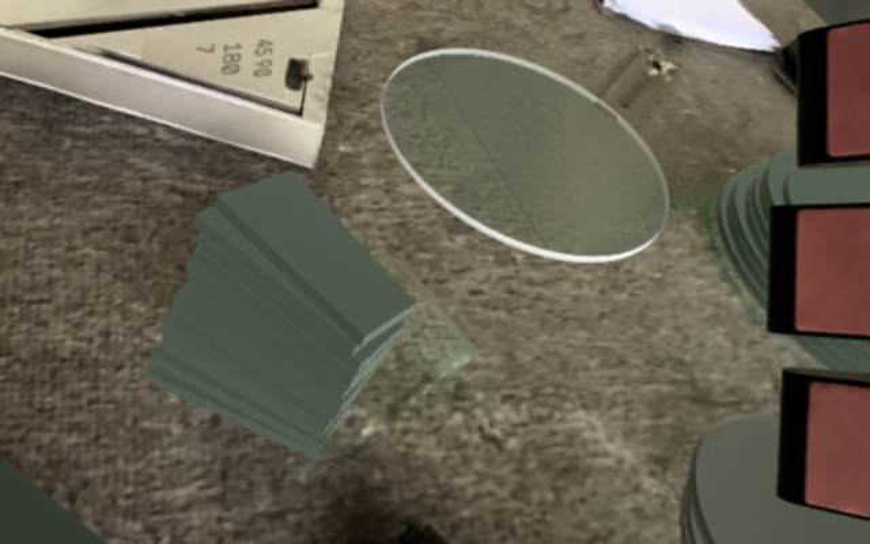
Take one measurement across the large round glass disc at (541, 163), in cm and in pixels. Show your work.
Physical size ≈ 16.7 cm
Edges: (386, 86), (663, 224)
Size in the image = √((663 − 386)² + (224 − 86)²) = 309 px
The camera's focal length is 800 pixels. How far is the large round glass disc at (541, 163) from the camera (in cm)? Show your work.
Distance = focal length × physical size ÷ size in the image = 800 × 16.7 ÷ 309 = 43.2 cm
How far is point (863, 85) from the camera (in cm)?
14.5
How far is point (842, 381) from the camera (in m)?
0.15
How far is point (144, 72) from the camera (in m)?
0.34
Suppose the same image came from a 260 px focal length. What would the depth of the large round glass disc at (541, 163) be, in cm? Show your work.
Distance = focal length × physical size ÷ size in the image = 260 × 16.7 ÷ 309 = 14.1 cm
